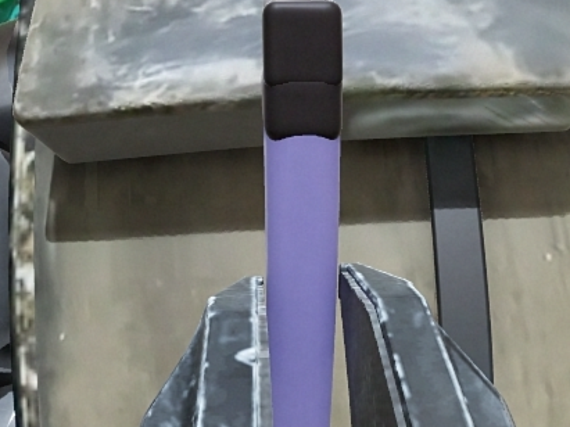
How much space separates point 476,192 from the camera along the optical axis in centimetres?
18.6

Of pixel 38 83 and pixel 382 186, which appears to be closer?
pixel 38 83

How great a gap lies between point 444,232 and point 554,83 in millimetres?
56

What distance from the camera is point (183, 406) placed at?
0.068 metres

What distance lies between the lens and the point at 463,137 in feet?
0.625

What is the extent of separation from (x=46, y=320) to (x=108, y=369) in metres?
0.028

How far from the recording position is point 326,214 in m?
0.089

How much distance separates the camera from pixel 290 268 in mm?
91

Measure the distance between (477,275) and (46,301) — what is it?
0.140m

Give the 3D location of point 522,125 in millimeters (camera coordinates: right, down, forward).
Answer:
(75, -27, 181)

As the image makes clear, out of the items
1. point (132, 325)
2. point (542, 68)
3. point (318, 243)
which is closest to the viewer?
point (318, 243)

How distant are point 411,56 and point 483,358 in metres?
0.090

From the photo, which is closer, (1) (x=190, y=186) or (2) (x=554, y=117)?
(2) (x=554, y=117)

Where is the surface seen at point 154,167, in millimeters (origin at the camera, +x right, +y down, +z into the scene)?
(-44, -16, 202)

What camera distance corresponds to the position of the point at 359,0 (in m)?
0.167

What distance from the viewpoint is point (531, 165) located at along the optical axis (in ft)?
0.624

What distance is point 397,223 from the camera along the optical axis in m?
0.190
